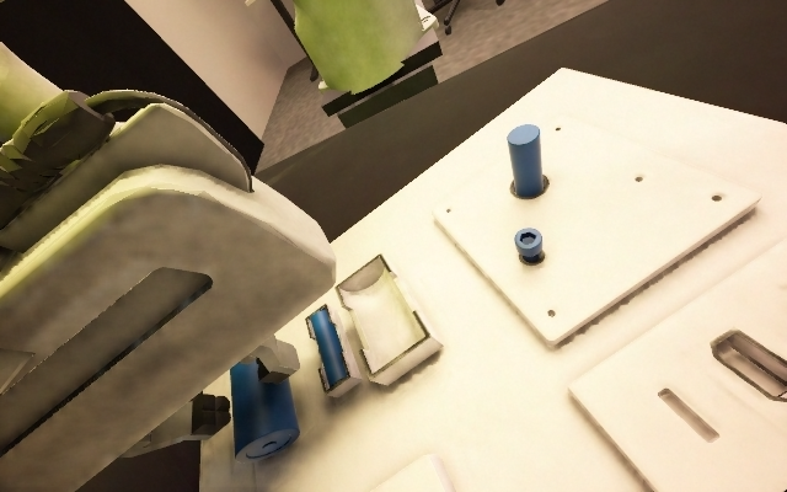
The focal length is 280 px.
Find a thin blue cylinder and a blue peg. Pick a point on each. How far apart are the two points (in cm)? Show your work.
Thin blue cylinder: pixel (326, 341), depth ≈ 17.5 cm
Blue peg: pixel (531, 165), depth ≈ 15.1 cm
Difference in the image plane ≈ 15.6 cm
Depth difference = 17.5 - 15.1 = 2.4 cm
Total distance = sqrt(difference in the image plane^2 + depth difference^2) = sqrt(15.6^2 + 2.4^2) = 15.8 cm
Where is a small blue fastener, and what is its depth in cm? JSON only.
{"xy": [529, 239], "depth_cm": 14.2}
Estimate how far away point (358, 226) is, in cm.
23.8
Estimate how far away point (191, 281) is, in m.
0.09
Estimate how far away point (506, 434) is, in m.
0.12
